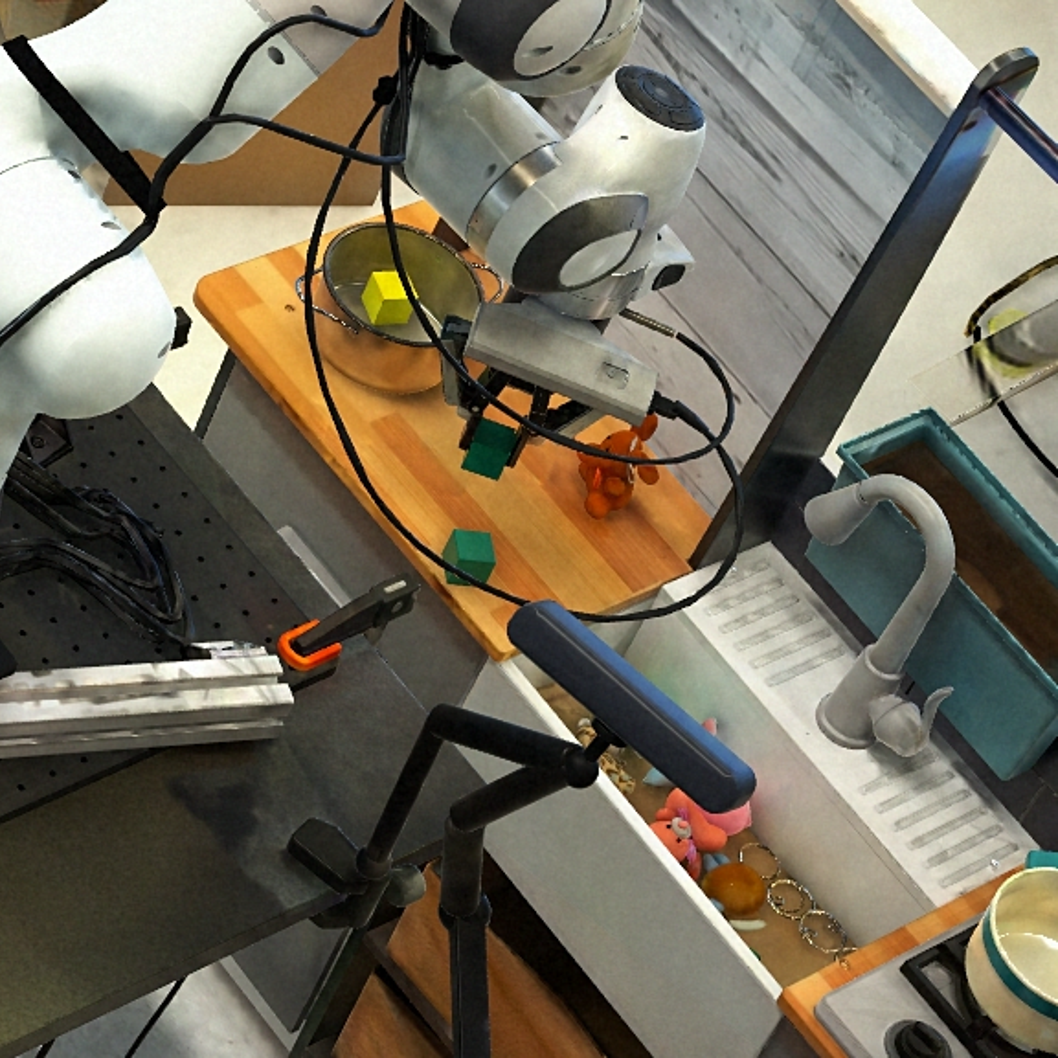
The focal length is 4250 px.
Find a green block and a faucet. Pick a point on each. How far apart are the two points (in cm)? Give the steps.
Green block: at (498, 447), depth ≈ 307.9 cm
Faucet: at (836, 515), depth ≈ 305.4 cm
Gap in the image plane ≈ 24.7 cm
Depth gap = 307.9 - 305.4 = 2.5 cm
Total distance = √(gap in the image plane² + depth gap²) = √(24.7² + 2.5²) = 24.8 cm
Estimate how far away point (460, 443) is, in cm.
308.4
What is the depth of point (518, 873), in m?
3.147
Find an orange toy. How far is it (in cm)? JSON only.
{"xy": [724, 878], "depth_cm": 309.5}
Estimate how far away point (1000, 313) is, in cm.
442.4
